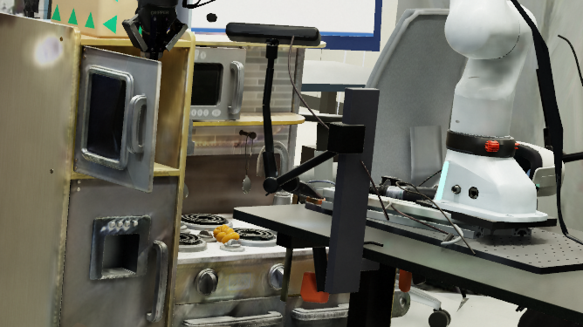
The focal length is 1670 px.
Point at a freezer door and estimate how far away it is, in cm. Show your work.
Pixel: (106, 78)
Edges: (112, 182), (122, 53)
Size in the image = sqrt((122 - 112)^2 + (182 - 53)^2) = 129 px
True size: about 23.9 cm
Depth = focal length * true size / size in the image = 1670 * 23.9 / 129 = 309.4 cm
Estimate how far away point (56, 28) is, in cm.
317.8
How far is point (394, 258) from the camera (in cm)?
288.2
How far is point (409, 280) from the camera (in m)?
3.47
